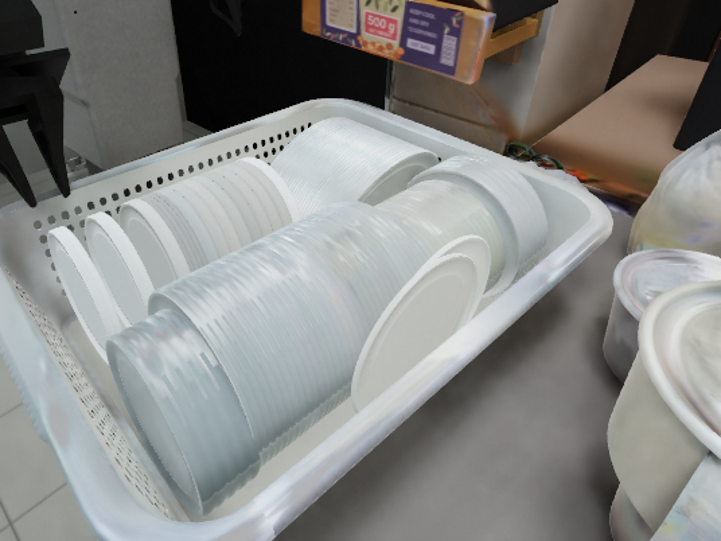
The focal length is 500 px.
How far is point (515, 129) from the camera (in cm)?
67.9
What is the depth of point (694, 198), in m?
0.440
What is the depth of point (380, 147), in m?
0.457
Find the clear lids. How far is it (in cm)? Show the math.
Position in the image: (162, 401)
Edges: (140, 321), (228, 497)
Apparent span = √((228 - 140)² + (497 - 321)²) = 197 px
Physical span ≈ 11.2 cm
Distance = focal length × physical span / apparent span = 500 × 11.2 / 197 = 28.4 cm
